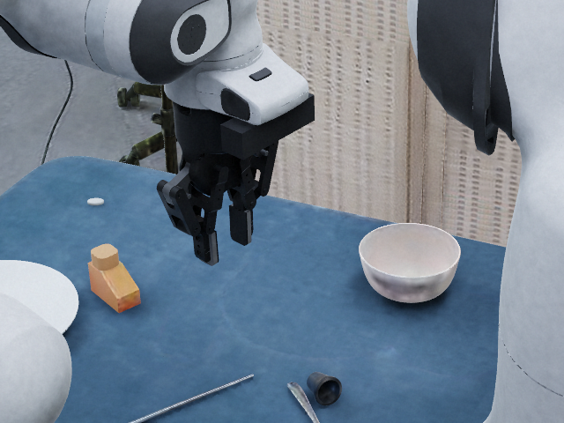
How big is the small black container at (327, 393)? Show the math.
True size ≈ 3.7 cm
Opposite edges: (306, 384), (340, 394)
Size in the image = sqrt((340 - 306)^2 + (394 - 384)^2) = 35 px
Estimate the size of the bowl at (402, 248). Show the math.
True size ≈ 11.0 cm
Opposite edges: (361, 263), (458, 263)
Size in the image = 458 - 361 = 97 px
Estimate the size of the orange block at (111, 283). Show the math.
True size ≈ 8.2 cm
Opposite edges: (92, 248), (126, 310)
Size in the image = sqrt((126 - 92)^2 + (310 - 248)^2) = 71 px
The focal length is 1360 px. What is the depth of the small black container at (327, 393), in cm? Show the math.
Depth = focal length * true size / size in the image = 1360 * 3.7 / 35 = 143.8 cm
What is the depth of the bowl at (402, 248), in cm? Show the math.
Depth = focal length * true size / size in the image = 1360 * 11.0 / 97 = 154.2 cm
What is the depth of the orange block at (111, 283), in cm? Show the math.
Depth = focal length * true size / size in the image = 1360 * 8.2 / 71 = 157.1 cm
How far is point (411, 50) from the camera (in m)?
2.285
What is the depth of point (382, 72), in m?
2.345
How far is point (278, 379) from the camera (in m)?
1.469
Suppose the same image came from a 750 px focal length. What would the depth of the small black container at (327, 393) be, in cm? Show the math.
Depth = focal length * true size / size in the image = 750 * 3.7 / 35 = 79.3 cm
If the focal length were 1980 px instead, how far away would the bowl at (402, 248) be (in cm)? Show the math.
Depth = focal length * true size / size in the image = 1980 * 11.0 / 97 = 224.5 cm
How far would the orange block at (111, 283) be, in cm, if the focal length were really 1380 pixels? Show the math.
Depth = focal length * true size / size in the image = 1380 * 8.2 / 71 = 159.4 cm
